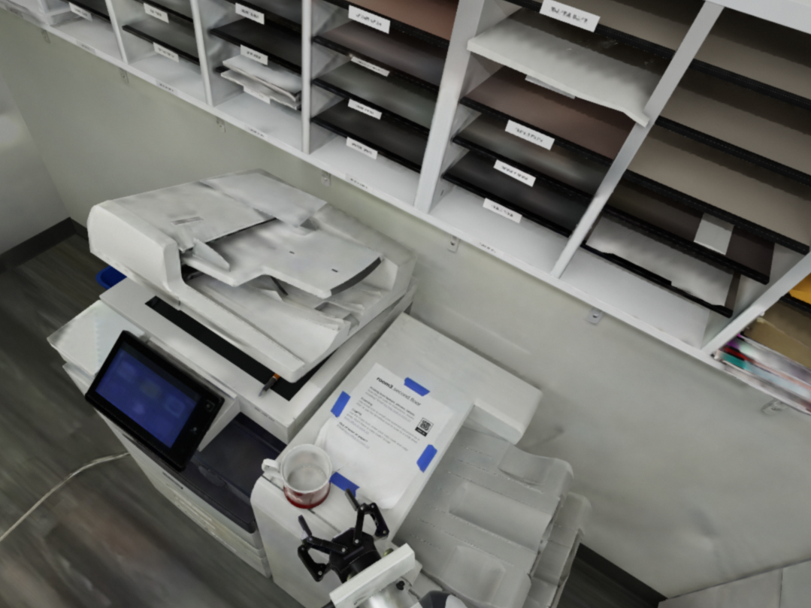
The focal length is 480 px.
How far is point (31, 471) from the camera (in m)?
1.854
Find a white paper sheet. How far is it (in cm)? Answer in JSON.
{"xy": [391, 467], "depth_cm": 97.4}
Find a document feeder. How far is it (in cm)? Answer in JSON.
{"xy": [191, 229], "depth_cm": 96.3}
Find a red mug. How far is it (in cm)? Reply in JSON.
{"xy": [305, 464], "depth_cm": 94.6}
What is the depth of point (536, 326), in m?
1.271
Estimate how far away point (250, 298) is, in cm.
103.2
